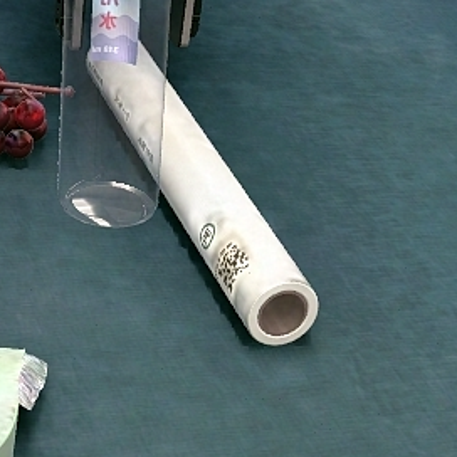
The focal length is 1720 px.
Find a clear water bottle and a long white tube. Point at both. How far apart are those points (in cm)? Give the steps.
Clear water bottle: pixel (126, 182), depth ≈ 94.1 cm
Long white tube: pixel (262, 294), depth ≈ 85.9 cm
Gap across the image ≈ 9.9 cm
Depth gap = 94.1 - 85.9 = 8.2 cm
Straight-line distance = √(gap across the image² + depth gap²) = √(9.9² + 8.2²) = 12.9 cm
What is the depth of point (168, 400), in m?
0.826
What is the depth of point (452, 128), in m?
1.138
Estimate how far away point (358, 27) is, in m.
1.261
